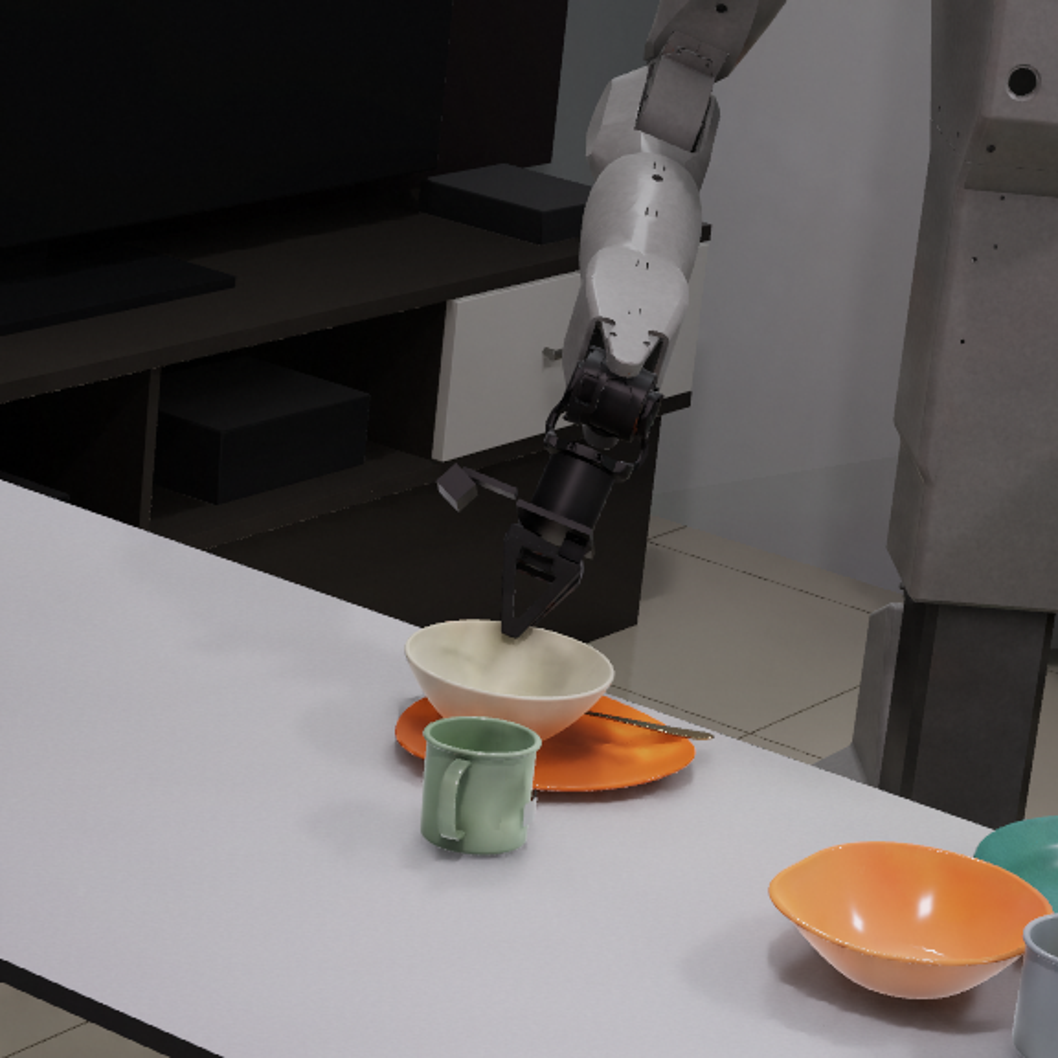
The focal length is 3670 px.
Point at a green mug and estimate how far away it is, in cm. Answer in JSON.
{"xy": [465, 812], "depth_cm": 271.0}
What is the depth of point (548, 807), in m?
2.830
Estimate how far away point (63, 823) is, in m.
2.692
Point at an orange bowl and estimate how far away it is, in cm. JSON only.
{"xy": [928, 915], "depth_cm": 265.9}
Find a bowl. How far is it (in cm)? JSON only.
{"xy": [553, 684], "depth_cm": 297.9}
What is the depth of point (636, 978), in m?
2.552
